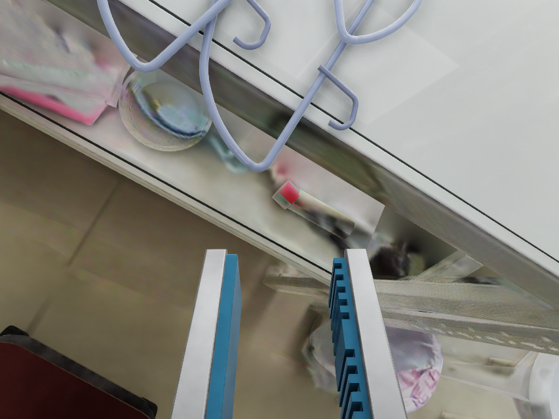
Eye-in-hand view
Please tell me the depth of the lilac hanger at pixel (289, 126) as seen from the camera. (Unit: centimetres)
Looking through the camera, the lilac hanger at pixel (289, 126) is about 24.2 cm away.
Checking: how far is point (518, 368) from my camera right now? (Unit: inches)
Relative to the camera, point (518, 368) sits at a depth of 36.7 in.
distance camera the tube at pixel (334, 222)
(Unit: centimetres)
The z-distance from the camera to the tube at pixel (334, 222) is 67.8 cm.
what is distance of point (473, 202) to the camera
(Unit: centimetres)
Point (473, 202) sits 28.3 cm from the camera.
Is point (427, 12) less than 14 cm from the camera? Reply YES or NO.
NO
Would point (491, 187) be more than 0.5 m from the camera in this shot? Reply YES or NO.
NO
